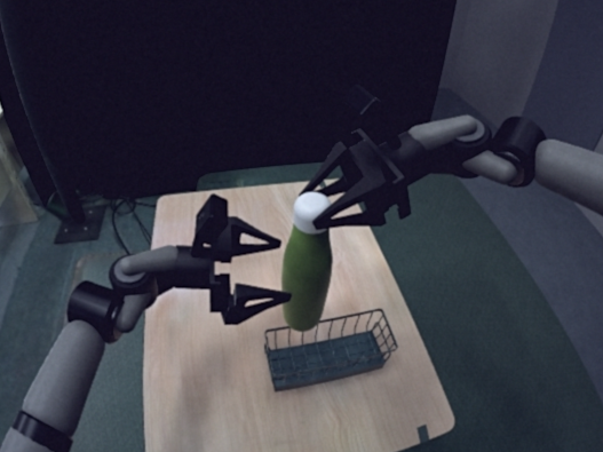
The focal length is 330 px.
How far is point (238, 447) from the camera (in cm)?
48.2
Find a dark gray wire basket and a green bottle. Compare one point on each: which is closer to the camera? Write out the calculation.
Dark gray wire basket: pixel (358, 346), depth ≈ 63.2 cm
Green bottle: pixel (307, 288), depth ≈ 42.2 cm
Comparison: 42.2 < 63.2
Answer: green bottle
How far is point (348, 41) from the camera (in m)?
1.79
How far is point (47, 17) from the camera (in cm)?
115.4
